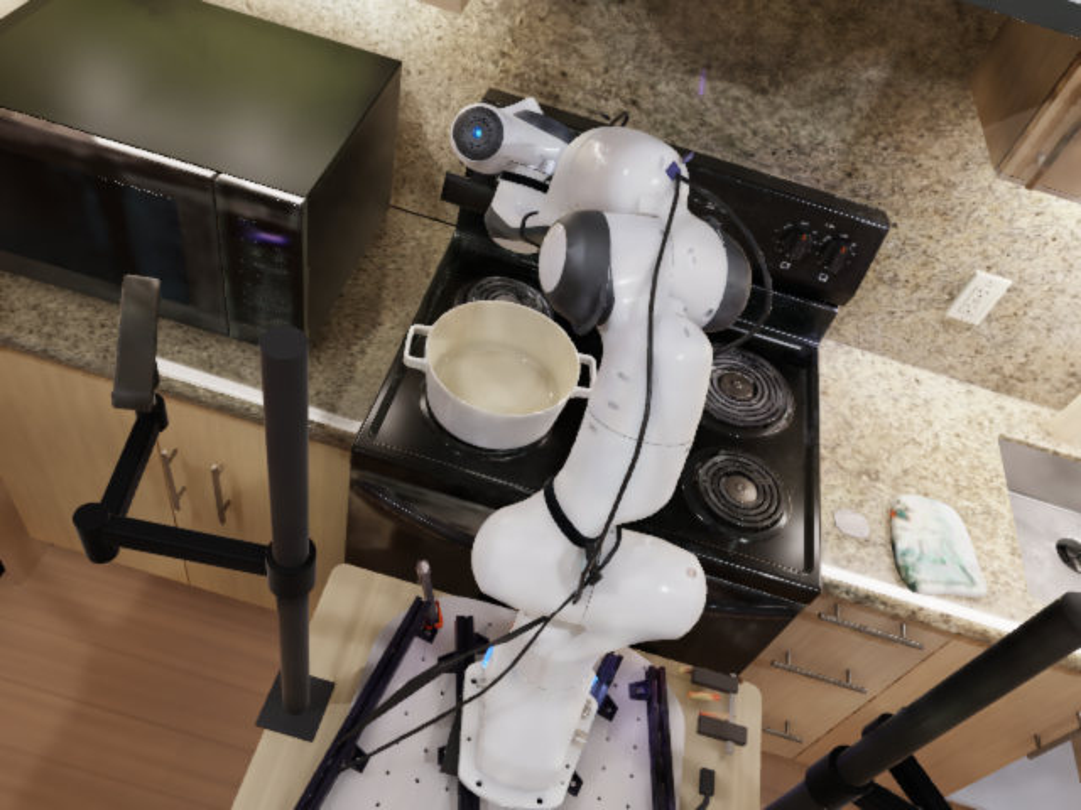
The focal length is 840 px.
To pick up the white pot at (495, 395), how wide is it across?
0.8 ft

Tell me the distance between the white pot at (495, 395) and the cloth at (931, 567).
2.6 ft

